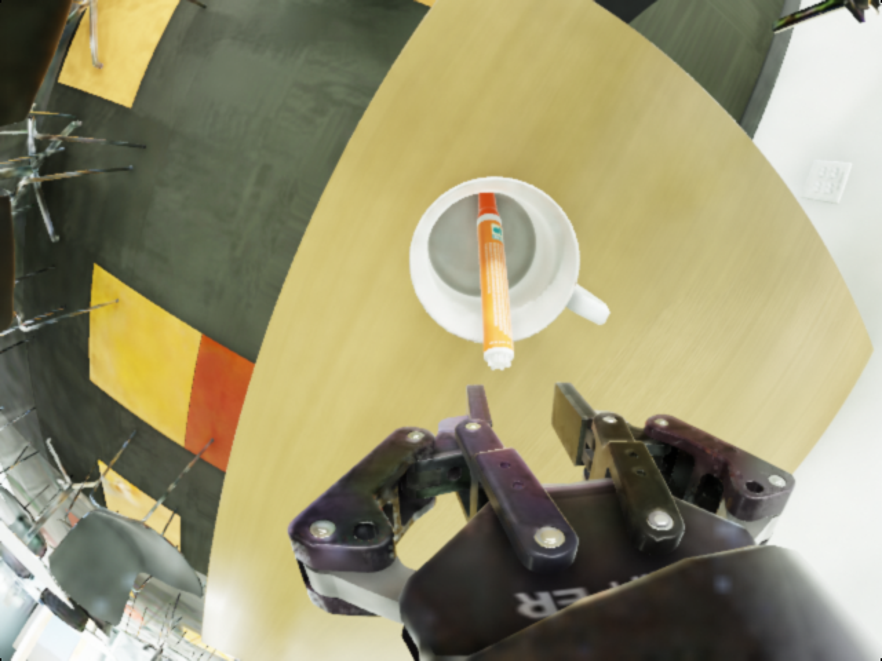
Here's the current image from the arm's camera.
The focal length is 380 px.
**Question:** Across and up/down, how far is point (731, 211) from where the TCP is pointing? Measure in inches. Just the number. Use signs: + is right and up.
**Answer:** 9, 5

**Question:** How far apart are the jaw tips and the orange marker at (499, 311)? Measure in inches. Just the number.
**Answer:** 2

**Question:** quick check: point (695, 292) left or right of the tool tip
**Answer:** right

